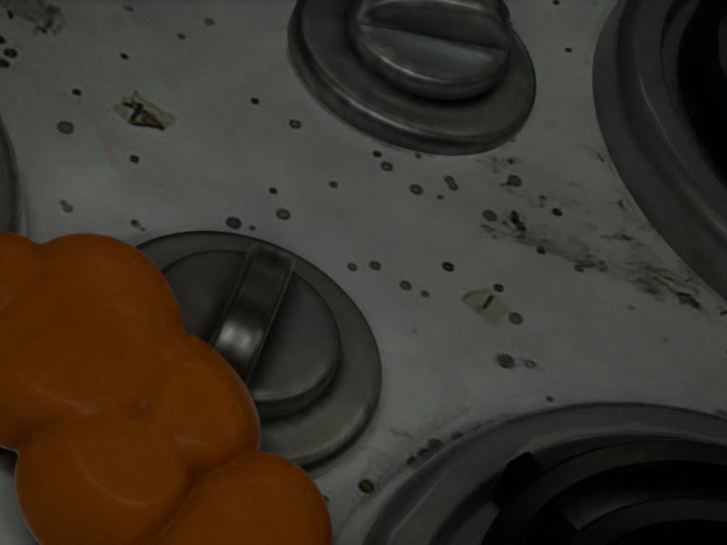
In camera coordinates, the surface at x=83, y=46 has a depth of 352 mm.
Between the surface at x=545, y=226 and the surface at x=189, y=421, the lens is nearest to the surface at x=189, y=421.
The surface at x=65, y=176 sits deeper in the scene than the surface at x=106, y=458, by 66 mm.
